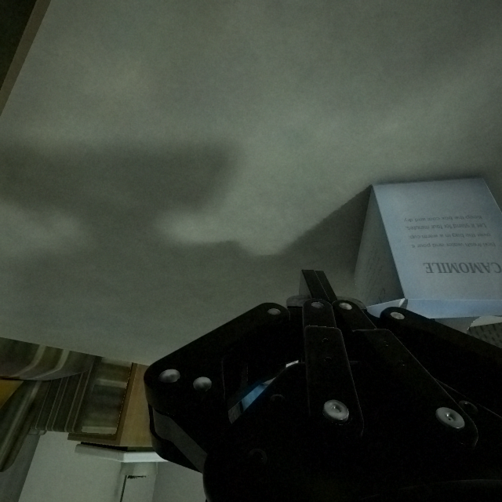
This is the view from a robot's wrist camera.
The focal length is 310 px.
quick one: wrist camera frame, up or down for the fingers to point at pixel (449,320) Answer: Direction: down.
Does the end effector need a leftward or rightward shift to align with pixel (255,299)? Answer: Hmm, left.
the move, not forward, that aims the claw at pixel (391,214)? (in m) Answer: That's 0.052 meters right and 0.034 meters up.
Tell me if pixel (449,320) is further right than the fingers. Reply YES or NO. Answer: YES
